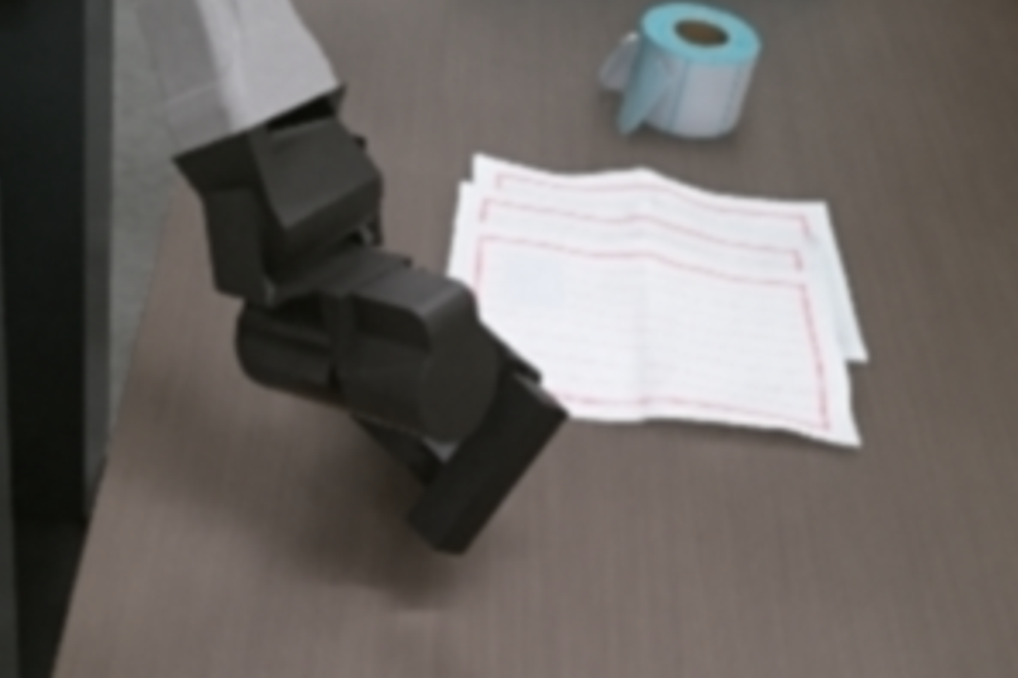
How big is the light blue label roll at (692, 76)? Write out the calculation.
Real span ~ 8.5 cm
Endpoints: (634, 62), (746, 90)
Apparent span = sqrt((746 - 634)**2 + (90 - 62)**2) = 115 px
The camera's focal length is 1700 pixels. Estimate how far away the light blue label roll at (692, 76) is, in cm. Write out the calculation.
Depth = focal length * real span / apparent span = 1700 * 8.5 / 115 = 125.7 cm
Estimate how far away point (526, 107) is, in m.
1.250
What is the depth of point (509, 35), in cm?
132.7
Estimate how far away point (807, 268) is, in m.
1.135
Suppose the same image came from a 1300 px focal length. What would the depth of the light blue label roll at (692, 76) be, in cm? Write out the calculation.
Depth = focal length * real span / apparent span = 1300 * 8.5 / 115 = 96.1 cm
